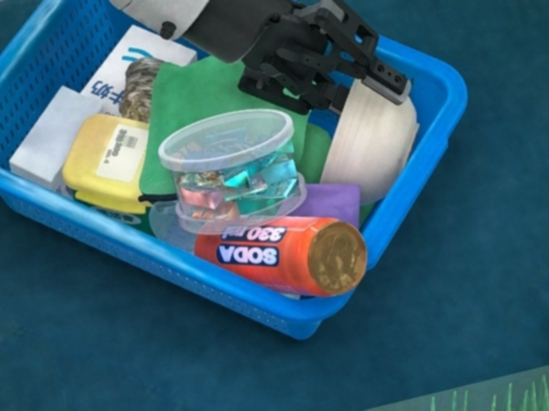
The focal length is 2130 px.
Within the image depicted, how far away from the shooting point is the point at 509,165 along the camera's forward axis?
69.13 inches

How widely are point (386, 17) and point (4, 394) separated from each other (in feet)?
1.584

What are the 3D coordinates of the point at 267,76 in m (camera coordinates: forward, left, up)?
(1.654, 0.006, 0.100)

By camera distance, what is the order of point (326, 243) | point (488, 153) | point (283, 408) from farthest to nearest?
point (488, 153)
point (283, 408)
point (326, 243)

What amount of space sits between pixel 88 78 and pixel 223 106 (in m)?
0.169

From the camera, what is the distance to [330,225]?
60.11 inches

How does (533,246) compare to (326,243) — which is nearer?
(326,243)

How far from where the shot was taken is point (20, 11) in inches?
73.43

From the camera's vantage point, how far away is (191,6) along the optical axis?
5.100 ft

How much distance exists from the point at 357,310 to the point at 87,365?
217 millimetres

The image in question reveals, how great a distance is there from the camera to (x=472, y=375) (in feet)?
5.384

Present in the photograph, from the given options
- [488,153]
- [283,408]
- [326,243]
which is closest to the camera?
[326,243]

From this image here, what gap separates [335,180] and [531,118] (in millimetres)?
225

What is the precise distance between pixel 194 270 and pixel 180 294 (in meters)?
0.116

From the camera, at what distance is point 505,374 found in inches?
64.60

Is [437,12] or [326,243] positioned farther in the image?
[437,12]

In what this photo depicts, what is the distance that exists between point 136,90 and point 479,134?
11.43 inches

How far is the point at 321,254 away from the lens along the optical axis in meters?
1.522

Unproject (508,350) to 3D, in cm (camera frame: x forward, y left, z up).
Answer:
(165.3, -18.2, -11.3)

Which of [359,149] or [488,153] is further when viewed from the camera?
[488,153]

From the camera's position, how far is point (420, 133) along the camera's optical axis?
172.3 centimetres

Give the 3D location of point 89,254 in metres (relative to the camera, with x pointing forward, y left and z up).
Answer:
(1.715, 0.149, -0.040)

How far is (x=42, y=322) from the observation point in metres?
1.679
